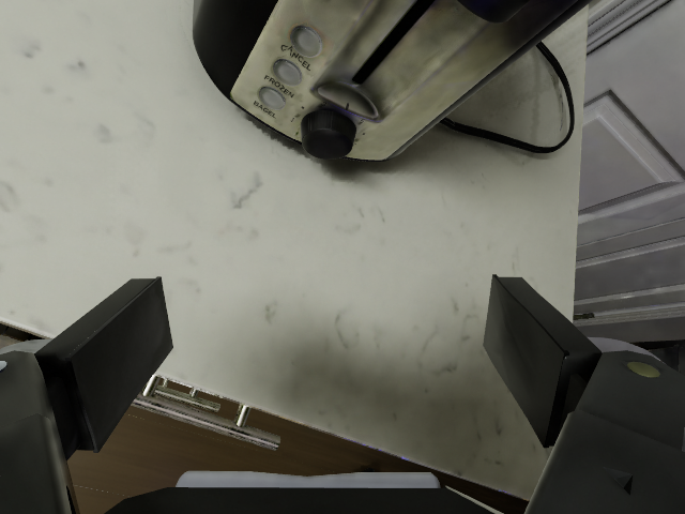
camera distance: point (x=14, y=230) less than the toaster power cord at (x=551, y=149)?

yes

distance camera point (x=15, y=103)

~0.179 metres

How far is point (x=273, y=139) from point (x=14, y=230)?

~0.135 metres

